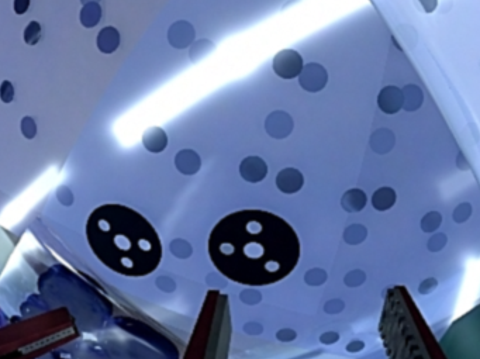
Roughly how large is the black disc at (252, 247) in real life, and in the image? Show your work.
Real span ≈ 4.6 cm
Edges: (208, 247), (299, 247)
Span in pixels = 299 - 208 = 91 px
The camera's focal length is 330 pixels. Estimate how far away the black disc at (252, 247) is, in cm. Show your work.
Distance = focal length × real span / span in pixels = 330 × 4.6 / 91 = 16.7 cm
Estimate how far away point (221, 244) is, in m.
0.16
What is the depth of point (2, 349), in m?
0.12
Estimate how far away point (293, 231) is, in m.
0.16
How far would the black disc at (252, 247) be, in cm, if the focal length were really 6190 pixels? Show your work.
Distance = focal length × real span / span in pixels = 6190 × 4.6 / 91 = 312.9 cm
